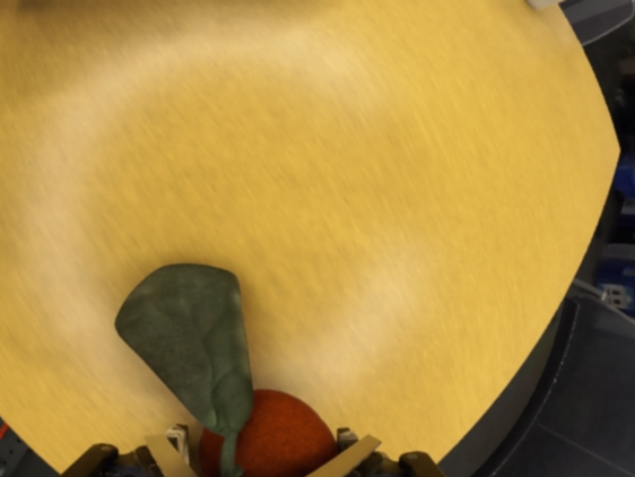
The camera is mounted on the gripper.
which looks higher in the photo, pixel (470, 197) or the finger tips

In the photo, pixel (470, 197) appears higher than the finger tips.

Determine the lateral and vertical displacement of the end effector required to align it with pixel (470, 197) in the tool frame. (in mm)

Lining the jaws up with pixel (470, 197) requires a translation of 161 mm right and 163 mm up.

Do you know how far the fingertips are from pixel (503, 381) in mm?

Straight-line range from the fingertips to pixel (503, 381): 255 mm.

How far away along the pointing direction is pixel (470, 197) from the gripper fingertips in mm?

The forward distance from the fingertips along the tool axis to pixel (470, 197) is 23 mm.

